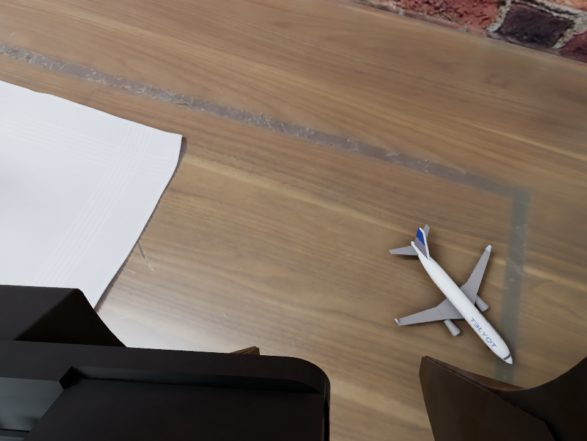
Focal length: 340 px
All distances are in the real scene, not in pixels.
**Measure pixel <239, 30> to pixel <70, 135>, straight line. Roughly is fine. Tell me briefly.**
They're about 10 inches apart.

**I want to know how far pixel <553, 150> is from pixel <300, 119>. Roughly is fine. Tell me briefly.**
It comes to 13 inches.

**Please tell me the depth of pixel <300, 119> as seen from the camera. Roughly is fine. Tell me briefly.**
Roughly 17 inches.

